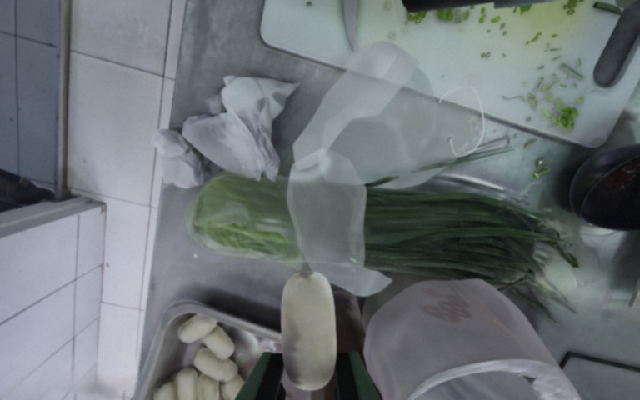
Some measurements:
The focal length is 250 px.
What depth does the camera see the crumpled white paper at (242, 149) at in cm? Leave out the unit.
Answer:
24.3
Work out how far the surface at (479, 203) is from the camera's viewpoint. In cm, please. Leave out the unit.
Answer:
27.7
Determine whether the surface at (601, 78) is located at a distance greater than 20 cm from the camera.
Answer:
yes
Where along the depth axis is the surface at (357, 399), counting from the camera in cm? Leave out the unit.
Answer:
9.6
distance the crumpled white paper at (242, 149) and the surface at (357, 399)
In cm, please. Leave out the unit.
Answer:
21.2
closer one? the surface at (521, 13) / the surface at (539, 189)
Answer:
surface at (521, 13)
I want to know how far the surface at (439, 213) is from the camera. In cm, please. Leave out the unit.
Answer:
25.7
